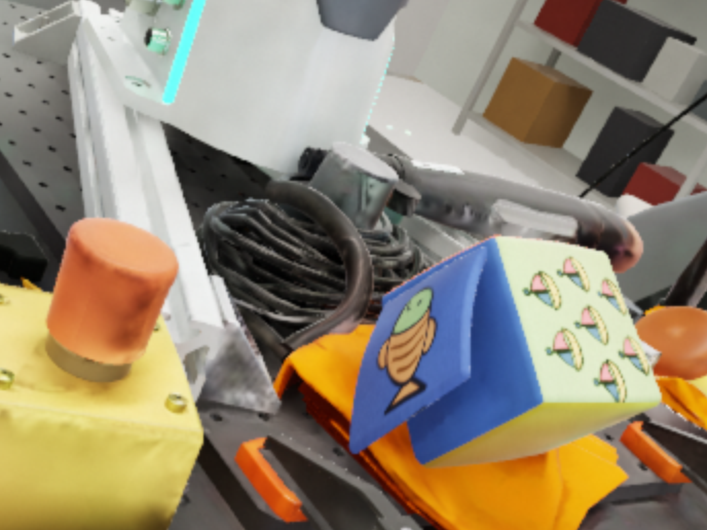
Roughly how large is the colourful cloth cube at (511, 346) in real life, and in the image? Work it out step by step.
True span ≈ 12.9 cm
Edge pixels: (351, 409), (624, 303)
Span in pixels = √((624 - 351)² + (409 - 303)²) = 293 px
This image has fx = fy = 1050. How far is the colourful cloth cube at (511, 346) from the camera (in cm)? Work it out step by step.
Depth = focal length × true span / span in pixels = 1050 × 12.9 / 293 = 46.2 cm
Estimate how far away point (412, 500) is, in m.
0.431
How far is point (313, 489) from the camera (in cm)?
39.8
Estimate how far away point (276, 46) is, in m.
0.591
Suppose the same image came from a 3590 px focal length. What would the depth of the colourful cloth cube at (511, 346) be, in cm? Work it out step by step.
Depth = focal length × true span / span in pixels = 3590 × 12.9 / 293 = 158.1 cm
